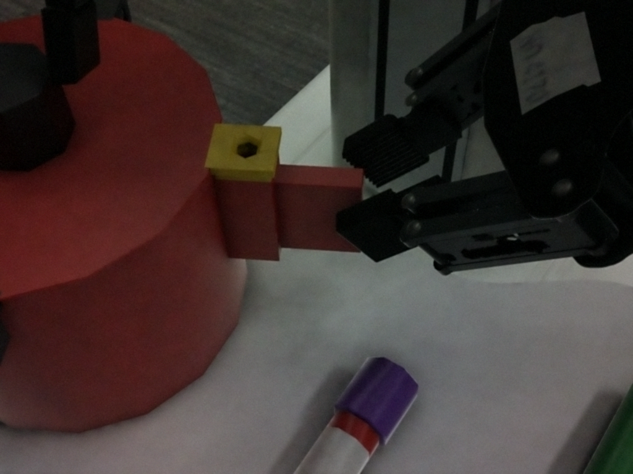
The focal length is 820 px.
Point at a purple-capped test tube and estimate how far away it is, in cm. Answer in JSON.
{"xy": [387, 395], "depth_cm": 25.4}
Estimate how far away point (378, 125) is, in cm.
24.4
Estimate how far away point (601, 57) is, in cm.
18.9
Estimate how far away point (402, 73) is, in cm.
69.9
